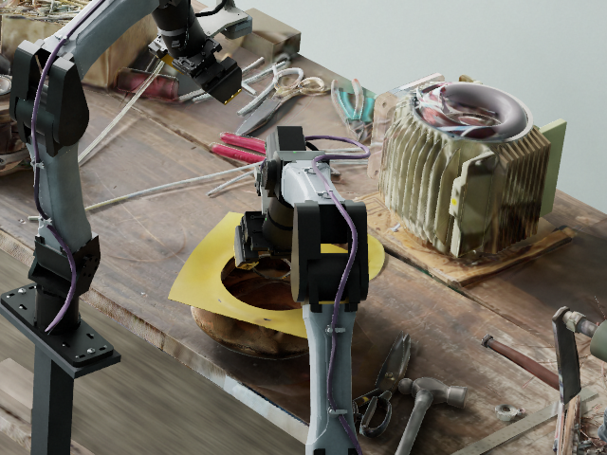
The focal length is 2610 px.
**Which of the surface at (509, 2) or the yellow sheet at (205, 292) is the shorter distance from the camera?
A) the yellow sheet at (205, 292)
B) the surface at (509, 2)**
A)

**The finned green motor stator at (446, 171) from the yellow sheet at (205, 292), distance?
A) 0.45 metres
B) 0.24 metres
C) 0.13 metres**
A)

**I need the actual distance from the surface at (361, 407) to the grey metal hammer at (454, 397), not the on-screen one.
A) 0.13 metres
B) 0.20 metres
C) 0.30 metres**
A)

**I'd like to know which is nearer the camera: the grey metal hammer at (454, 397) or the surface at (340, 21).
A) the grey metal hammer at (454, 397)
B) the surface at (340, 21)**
A)

